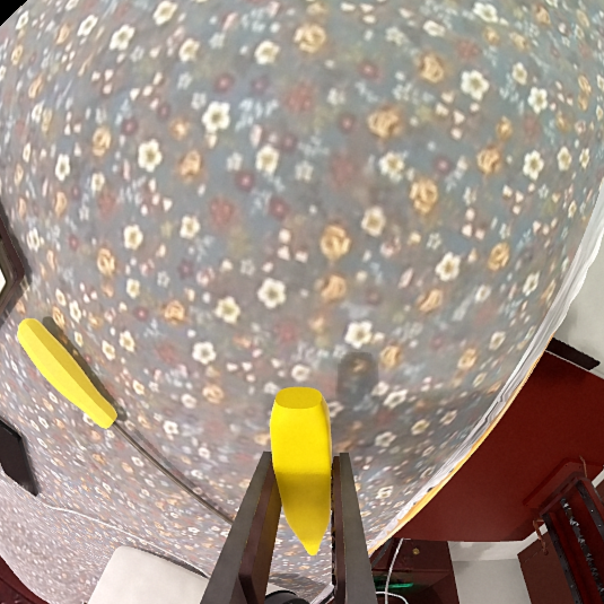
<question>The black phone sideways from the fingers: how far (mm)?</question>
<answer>left: 367</answer>
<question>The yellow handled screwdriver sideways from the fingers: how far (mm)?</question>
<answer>left: 140</answer>
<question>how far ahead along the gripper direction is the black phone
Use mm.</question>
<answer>91</answer>
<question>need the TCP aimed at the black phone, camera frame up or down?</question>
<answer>down</answer>
